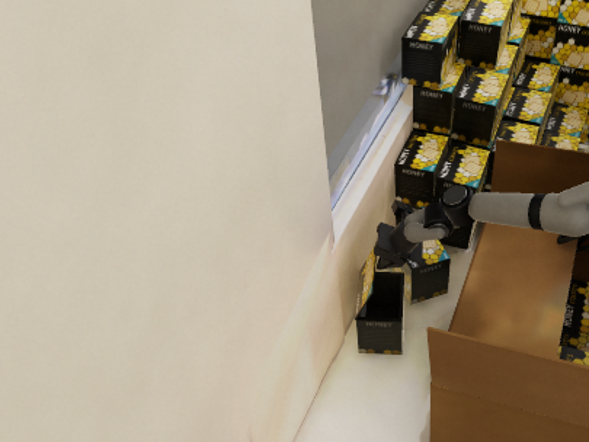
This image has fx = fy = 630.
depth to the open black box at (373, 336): 5 feet
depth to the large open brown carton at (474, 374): 3 feet
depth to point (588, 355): 3 feet
